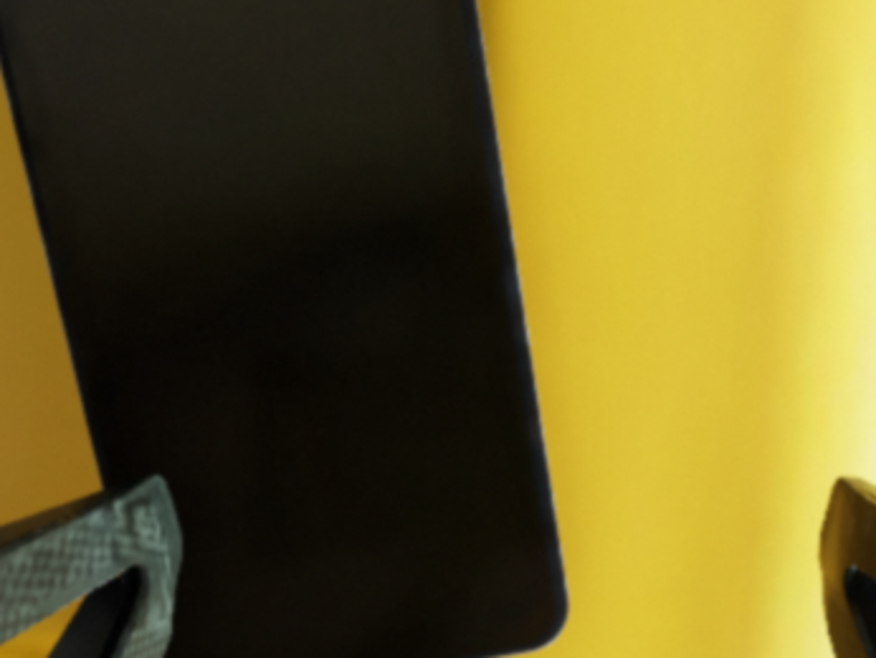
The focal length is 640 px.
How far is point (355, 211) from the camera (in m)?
0.11
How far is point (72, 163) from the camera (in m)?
0.11
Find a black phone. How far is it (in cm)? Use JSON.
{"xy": [226, 145], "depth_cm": 10.8}
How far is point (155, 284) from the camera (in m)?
0.11
